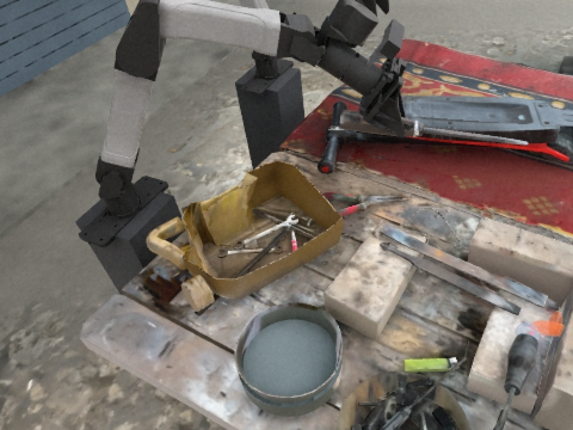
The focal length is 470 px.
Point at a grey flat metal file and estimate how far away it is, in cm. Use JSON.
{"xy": [469, 287], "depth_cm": 74.6}
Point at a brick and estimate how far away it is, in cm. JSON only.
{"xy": [369, 303], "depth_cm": 72.3}
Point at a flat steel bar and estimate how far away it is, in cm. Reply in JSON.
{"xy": [536, 299], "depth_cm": 73.1}
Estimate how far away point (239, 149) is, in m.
2.38
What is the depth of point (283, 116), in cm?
137.6
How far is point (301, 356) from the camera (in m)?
0.69
